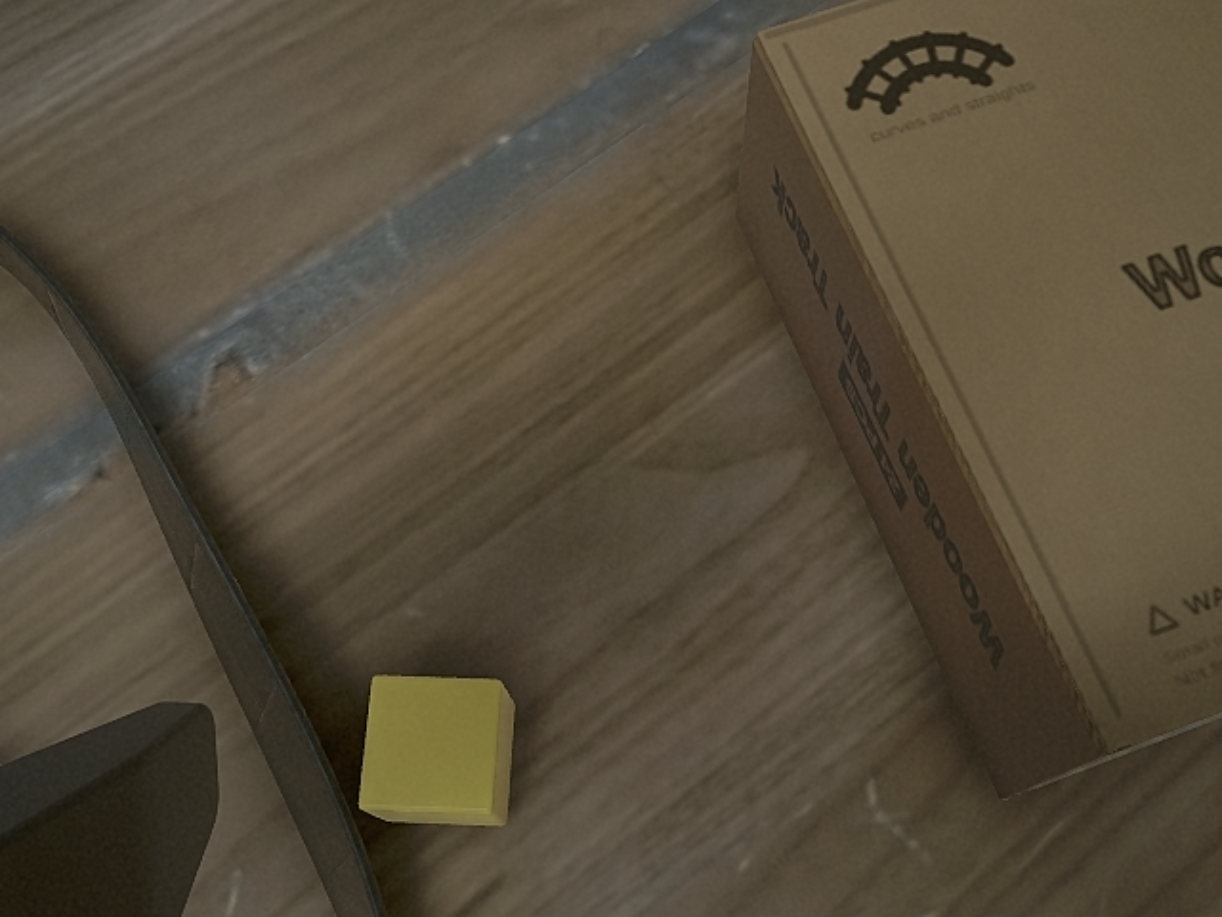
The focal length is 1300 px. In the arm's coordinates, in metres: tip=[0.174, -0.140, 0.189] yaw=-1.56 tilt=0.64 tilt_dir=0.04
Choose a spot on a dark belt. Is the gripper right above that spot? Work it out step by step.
Dark belt: at (302, 767)
Spot straight below the gripper: (692, 882)
Gap right in the picture ≈ -0.077 m
Gap up in the picture ≈ 0.018 m
Picture right, in the arm's axes = (cos(yaw), sin(yaw)) = (cos(-1.56), sin(-1.56)) = (0.011, -1.000)
Picture up, in the arm's axes = (-sin(yaw), cos(yaw)) = (1.000, 0.011)
Move = gap right · picture right + gap up · picture up = -0.077 · (0.011, -1.000) + 0.018 · (1.000, 0.011) = (0.017, 0.077) m
Goal = tip + move = (0.174, -0.140) + (0.017, 0.077) = (0.191, -0.063) m
Distance to move = √(0.017² + 0.077²) = 0.079 m
Lined up (within 0.02 m)? 0.079 ≥ 0.02, so no
